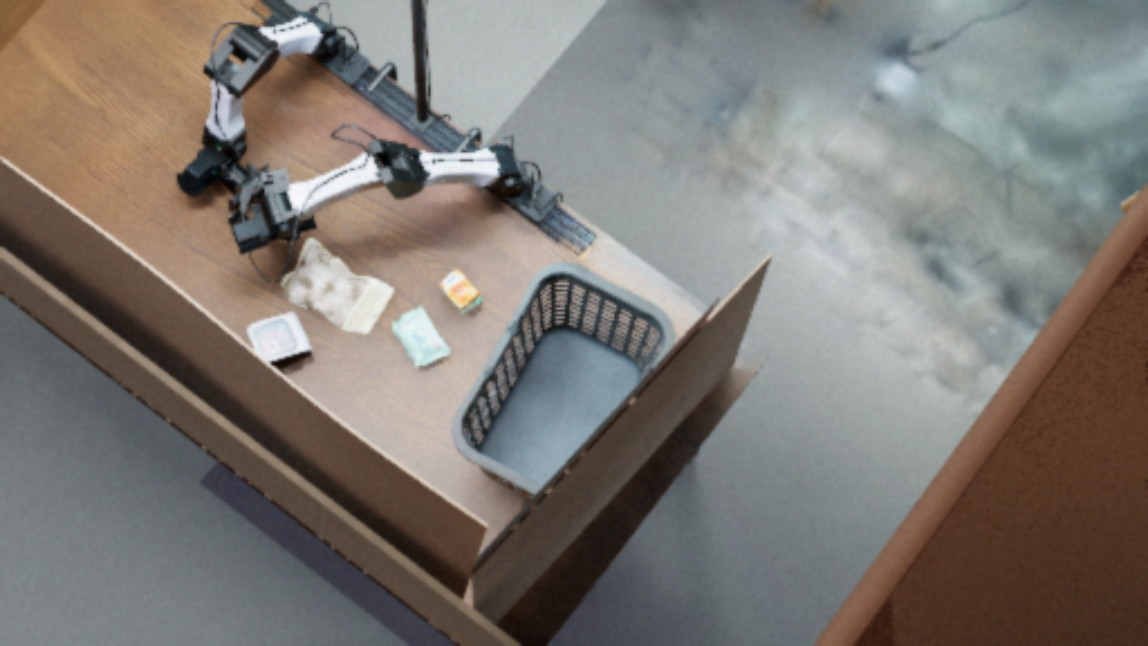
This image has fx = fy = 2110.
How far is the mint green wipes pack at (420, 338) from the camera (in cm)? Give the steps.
True size: about 11.6 cm
Edge pixels: (405, 314), (434, 360)
Size in the image = sqrt((434 - 405)^2 + (360 - 314)^2) = 54 px
Distance = focal length * true size / size in the image = 2110 * 11.6 / 54 = 453.3 cm
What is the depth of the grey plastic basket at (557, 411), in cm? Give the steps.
True size: about 45.2 cm
Edge pixels: (504, 484), (618, 284)
Size in the image = sqrt((618 - 504)^2 + (484 - 284)^2) = 230 px
Distance = focal length * true size / size in the image = 2110 * 45.2 / 230 = 414.7 cm
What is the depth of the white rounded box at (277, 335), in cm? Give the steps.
True size: about 10.6 cm
Edge pixels: (269, 318), (292, 365)
Size in the image = sqrt((292 - 269)^2 + (365 - 318)^2) = 52 px
Distance = focal length * true size / size in the image = 2110 * 10.6 / 52 = 430.1 cm
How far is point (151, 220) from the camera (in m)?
4.376
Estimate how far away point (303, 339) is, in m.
4.252
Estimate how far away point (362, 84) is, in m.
4.470
